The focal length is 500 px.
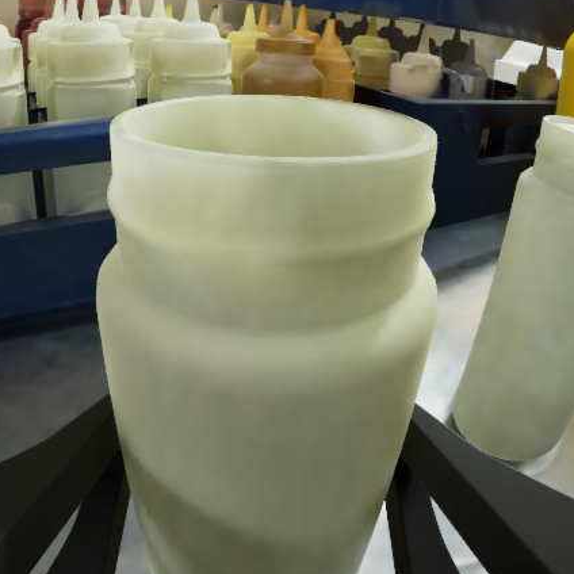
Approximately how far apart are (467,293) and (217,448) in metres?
0.310

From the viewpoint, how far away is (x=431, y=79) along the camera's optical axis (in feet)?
1.248

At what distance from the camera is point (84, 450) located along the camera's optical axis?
7.5 cm

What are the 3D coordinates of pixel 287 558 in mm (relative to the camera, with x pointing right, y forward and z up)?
(1, 83, -50)

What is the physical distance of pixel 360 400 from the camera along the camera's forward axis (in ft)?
0.218

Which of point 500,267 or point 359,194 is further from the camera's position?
point 500,267

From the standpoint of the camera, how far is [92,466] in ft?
0.258

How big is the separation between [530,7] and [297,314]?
449mm

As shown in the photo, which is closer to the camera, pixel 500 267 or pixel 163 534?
pixel 163 534

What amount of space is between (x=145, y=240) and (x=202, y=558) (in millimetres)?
63

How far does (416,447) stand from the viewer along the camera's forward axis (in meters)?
0.090

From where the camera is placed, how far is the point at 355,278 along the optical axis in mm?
61

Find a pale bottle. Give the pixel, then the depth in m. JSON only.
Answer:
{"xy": [205, 286], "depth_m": 0.060}

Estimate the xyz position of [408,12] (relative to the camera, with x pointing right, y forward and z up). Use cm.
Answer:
(10.0, 34.6, 21.1)

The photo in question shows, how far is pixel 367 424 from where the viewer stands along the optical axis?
2.77 inches

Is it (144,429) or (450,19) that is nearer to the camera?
(144,429)

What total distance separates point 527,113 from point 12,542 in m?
0.508

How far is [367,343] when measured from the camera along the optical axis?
6.5cm
